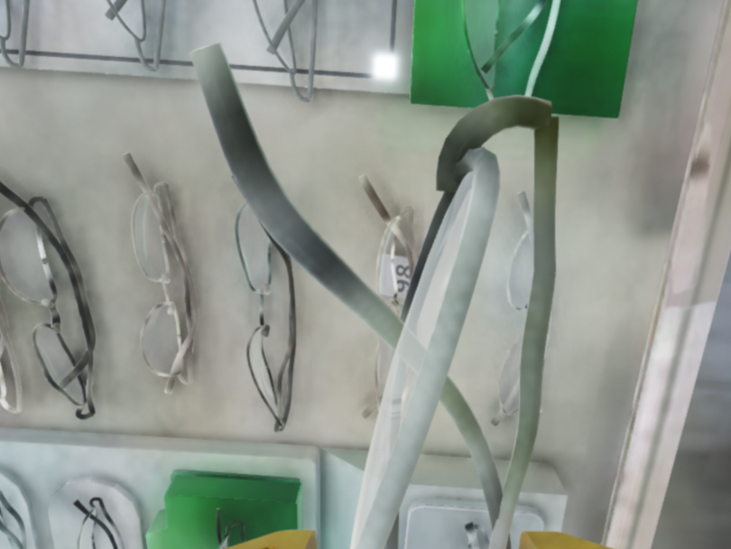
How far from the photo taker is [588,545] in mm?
86

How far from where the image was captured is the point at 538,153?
0.211 feet

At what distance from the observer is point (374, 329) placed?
68mm

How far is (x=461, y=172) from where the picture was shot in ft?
0.201

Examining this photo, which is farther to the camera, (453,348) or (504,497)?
(504,497)

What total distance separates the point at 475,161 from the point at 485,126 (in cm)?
1.1

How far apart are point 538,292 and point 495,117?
2.0 cm

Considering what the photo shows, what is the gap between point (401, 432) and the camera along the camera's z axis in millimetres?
44

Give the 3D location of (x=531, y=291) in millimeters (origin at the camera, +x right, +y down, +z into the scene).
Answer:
(18, 2, 72)

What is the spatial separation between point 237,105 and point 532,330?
0.039 m

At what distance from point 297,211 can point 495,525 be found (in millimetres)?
51

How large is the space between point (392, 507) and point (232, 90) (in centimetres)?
3.4

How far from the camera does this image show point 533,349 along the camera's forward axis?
0.240 feet

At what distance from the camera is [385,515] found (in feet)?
0.146

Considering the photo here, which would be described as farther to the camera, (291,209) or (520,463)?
(520,463)

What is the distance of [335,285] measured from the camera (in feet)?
0.209

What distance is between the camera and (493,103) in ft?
0.204

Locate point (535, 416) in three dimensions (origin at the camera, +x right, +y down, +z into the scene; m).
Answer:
(0.020, 0.017, 0.078)

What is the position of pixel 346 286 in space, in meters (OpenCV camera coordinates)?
(-0.002, 0.001, 0.064)
